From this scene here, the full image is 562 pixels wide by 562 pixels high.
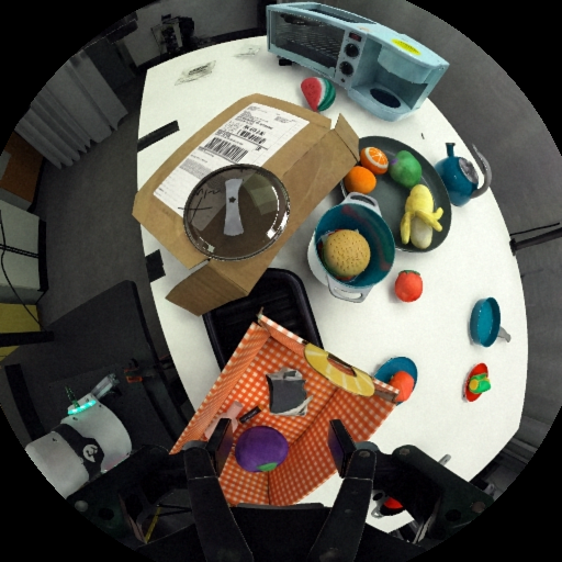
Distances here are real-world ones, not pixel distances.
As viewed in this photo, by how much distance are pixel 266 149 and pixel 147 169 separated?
0.308 m

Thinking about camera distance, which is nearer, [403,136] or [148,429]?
[148,429]

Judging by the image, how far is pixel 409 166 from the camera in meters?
0.290

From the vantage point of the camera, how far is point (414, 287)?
0.931ft

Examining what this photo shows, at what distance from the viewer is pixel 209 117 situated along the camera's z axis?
0.364 meters

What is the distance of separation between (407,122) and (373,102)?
132 mm

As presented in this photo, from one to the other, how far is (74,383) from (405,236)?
0.826m

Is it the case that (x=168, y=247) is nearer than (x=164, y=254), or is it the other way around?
(x=168, y=247)

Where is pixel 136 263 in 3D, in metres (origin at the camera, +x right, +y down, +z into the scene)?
(-0.887, -0.105, 1.089)

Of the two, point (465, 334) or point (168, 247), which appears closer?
point (168, 247)

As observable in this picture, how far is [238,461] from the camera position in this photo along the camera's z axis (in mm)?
210

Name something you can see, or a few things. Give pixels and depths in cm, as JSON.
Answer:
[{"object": "glass lid", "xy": [258, 216], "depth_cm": 19.5}, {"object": "blue pot", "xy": [378, 235], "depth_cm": 28.7}, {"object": "light blue toaster oven", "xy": [373, 81], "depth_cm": 34.5}, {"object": "blue kettle", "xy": [464, 191], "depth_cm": 30.5}, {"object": "brown cardboard box", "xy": [247, 131], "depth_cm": 22.6}, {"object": "yellow toy", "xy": [415, 224], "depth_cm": 29.7}]

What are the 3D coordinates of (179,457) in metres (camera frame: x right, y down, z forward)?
(-0.048, 0.083, 0.067)

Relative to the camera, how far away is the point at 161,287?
32.2 cm

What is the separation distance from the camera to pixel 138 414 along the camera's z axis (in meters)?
0.320

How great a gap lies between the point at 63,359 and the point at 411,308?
0.854 meters

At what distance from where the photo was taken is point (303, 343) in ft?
0.614

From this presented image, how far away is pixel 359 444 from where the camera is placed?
0.082 meters
